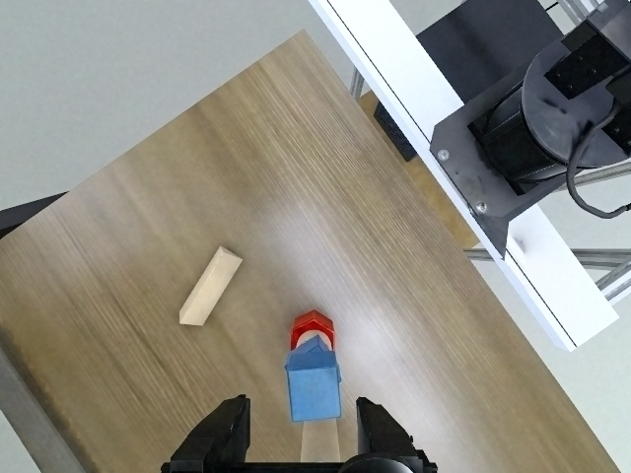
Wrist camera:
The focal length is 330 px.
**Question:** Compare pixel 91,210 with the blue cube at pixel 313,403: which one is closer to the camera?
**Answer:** the blue cube at pixel 313,403

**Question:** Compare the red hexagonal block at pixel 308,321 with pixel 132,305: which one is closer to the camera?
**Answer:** the red hexagonal block at pixel 308,321

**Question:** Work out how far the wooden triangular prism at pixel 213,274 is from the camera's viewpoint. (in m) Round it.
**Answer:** 0.30 m

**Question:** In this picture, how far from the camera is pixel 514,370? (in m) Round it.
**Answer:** 0.31 m

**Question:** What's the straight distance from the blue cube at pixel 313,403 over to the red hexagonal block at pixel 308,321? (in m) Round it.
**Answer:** 0.09 m

